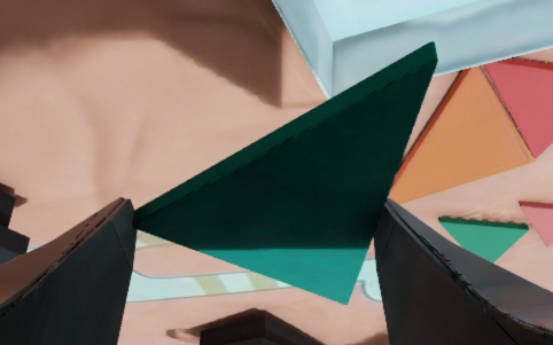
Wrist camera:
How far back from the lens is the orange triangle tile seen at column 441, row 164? 30.5 centimetres.
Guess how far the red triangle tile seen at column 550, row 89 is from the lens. 25.8 centimetres.
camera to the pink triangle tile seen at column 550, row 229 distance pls 36.6 centimetres.
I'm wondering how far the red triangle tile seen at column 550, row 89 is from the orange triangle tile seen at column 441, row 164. 6.6 centimetres.
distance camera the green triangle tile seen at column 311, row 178 13.0 centimetres.
